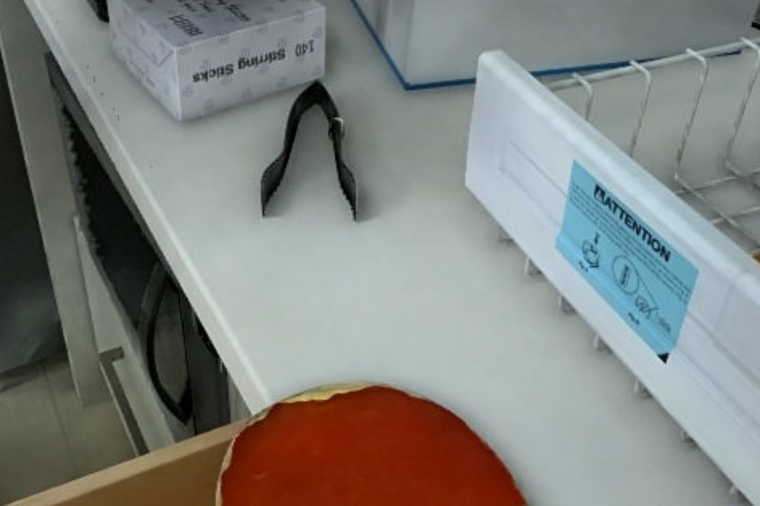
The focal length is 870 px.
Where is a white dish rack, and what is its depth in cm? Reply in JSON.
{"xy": [707, 327], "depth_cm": 39.3}
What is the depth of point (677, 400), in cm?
42.5
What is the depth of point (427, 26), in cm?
71.0
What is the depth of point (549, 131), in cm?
47.5
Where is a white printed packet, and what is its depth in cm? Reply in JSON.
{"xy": [190, 47], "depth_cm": 68.2}
